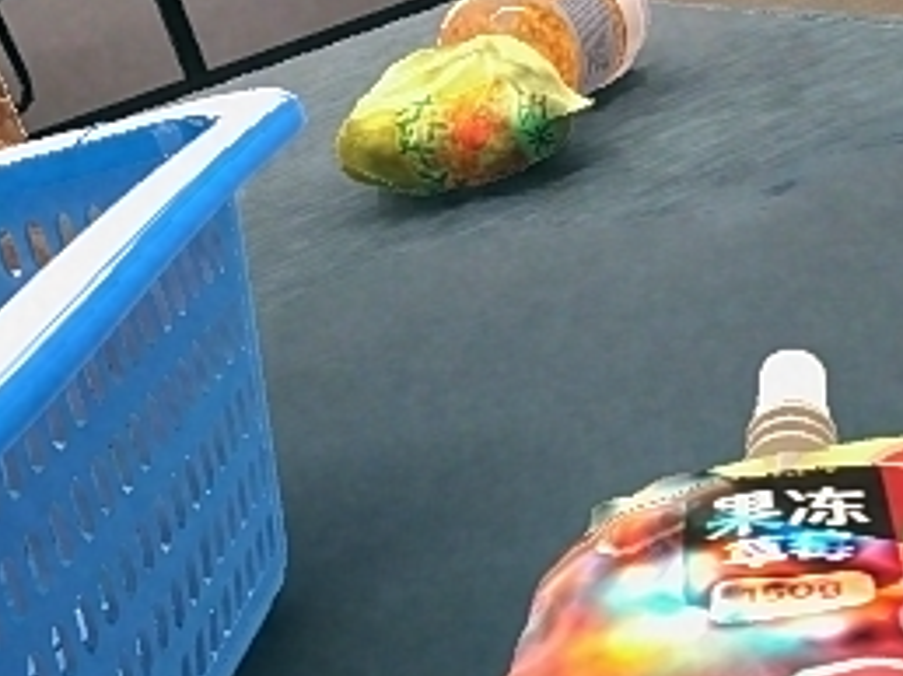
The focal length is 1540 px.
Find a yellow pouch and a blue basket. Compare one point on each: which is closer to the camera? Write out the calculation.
Yellow pouch: pixel (411, 138), depth ≈ 61.1 cm
Blue basket: pixel (152, 292), depth ≈ 28.0 cm
Compare the depths: 28.0 < 61.1
Closer to the camera: blue basket
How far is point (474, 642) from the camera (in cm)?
31.2
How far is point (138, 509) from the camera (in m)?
0.264
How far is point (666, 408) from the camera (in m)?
0.390
